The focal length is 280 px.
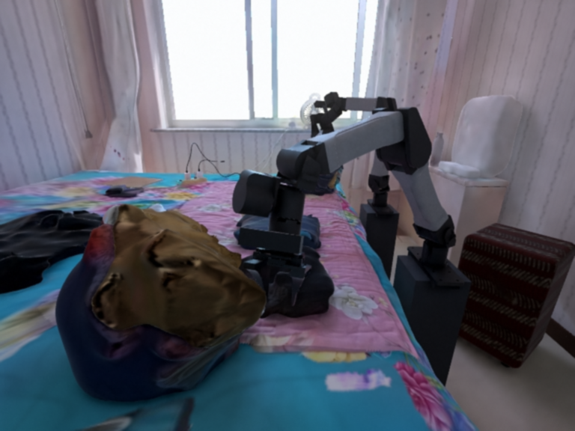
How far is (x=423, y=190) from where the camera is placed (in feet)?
2.03

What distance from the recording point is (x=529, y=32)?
1.36m

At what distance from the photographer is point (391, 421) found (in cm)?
38.7

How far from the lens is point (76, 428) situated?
36.7 cm

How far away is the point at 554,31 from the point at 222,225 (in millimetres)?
1672

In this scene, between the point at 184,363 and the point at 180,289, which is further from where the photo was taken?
the point at 184,363

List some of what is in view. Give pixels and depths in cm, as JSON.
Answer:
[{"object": "olive-brown garment", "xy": [180, 280], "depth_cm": 36.8}, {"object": "stool", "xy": [527, 283], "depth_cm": 93.0}, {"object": "white rounded slab", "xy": [490, 149], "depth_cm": 143.8}, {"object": "water bottle", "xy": [437, 143], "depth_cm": 182.6}]

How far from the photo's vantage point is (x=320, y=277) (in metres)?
0.62

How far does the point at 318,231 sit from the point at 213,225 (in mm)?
398

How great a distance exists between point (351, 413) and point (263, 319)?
0.23 m

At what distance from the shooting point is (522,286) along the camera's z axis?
94.4 cm

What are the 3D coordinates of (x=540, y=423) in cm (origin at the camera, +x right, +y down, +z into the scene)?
(78.6, 64.8, 86.1)

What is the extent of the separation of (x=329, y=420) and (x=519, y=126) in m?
1.69

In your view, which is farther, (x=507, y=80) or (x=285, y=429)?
(x=507, y=80)

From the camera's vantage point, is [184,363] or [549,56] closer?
[184,363]

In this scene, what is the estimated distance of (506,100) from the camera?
4.497 ft

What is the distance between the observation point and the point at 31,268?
706mm

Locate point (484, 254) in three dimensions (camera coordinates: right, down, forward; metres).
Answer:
(0.727, 0.143, 1.025)
